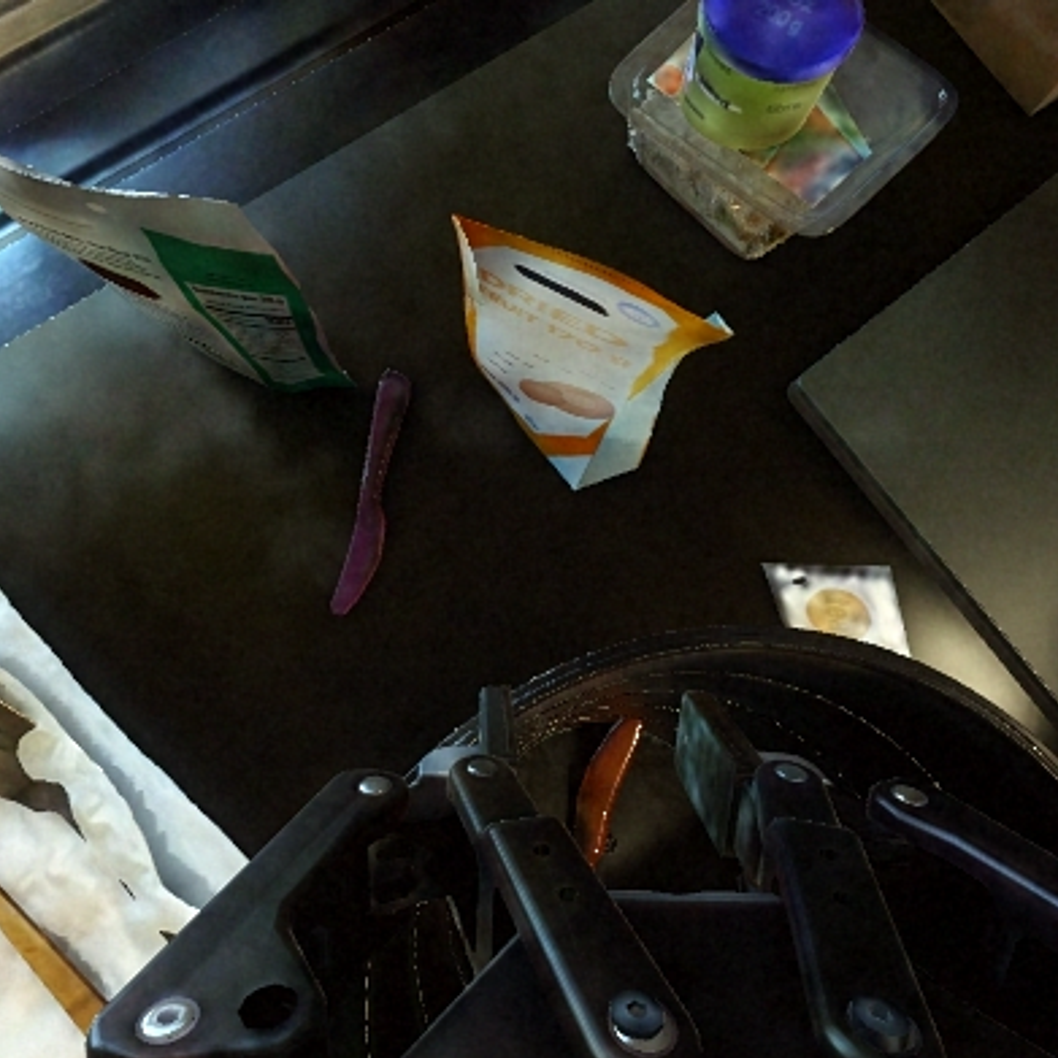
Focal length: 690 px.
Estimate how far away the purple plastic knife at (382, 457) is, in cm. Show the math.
Physical size ≈ 17.4 cm
Opposite edges: (349, 611), (401, 373)
Size in pixels = sqrt((401 - 349)^2 + (611 - 373)^2) = 244 px
Distance from the camera = focal length * physical size / size in pixels = 690 * 17.4 / 244 = 49.2 cm
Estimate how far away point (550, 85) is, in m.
0.528
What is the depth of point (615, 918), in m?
0.083
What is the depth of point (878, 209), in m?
0.524
